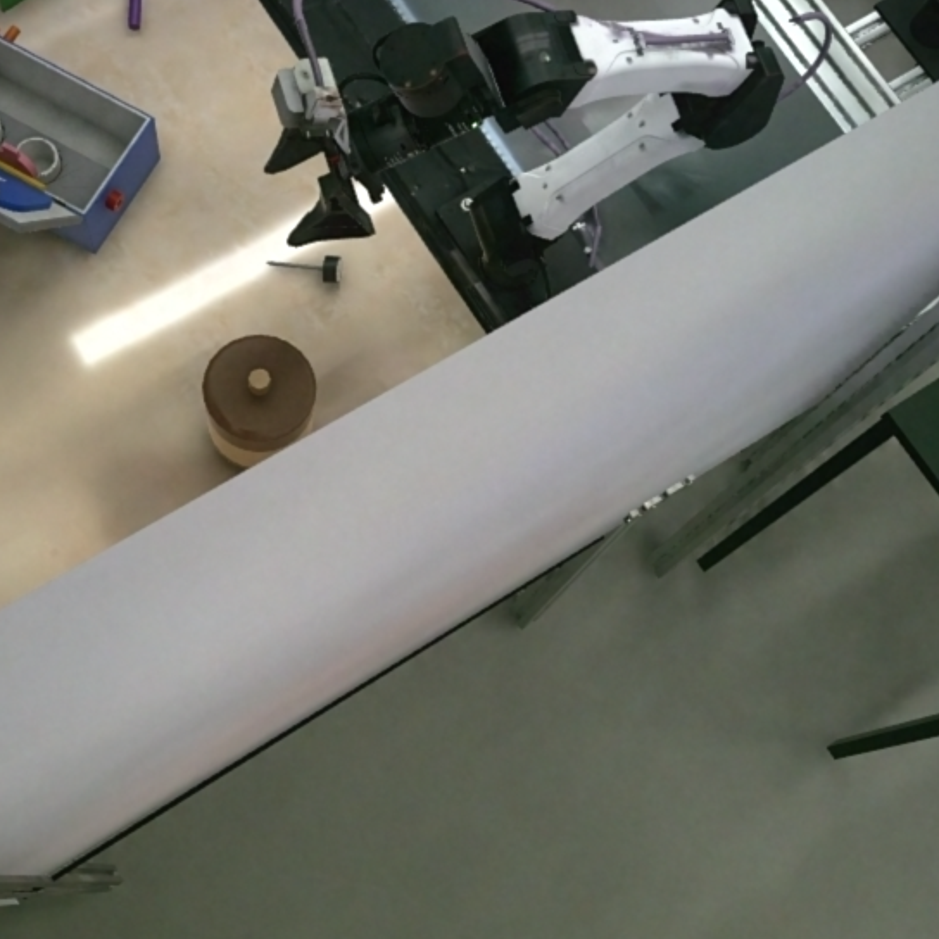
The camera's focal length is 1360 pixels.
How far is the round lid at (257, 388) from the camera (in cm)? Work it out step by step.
True span: about 11.3 cm
Edges: (201, 388), (315, 388)
Apparent span = 315 - 201 = 114 px
Depth = focal length * true span / apparent span = 1360 * 11.3 / 114 = 134.8 cm
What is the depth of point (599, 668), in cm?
221.3
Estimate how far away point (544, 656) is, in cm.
221.0
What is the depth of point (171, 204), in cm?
154.3
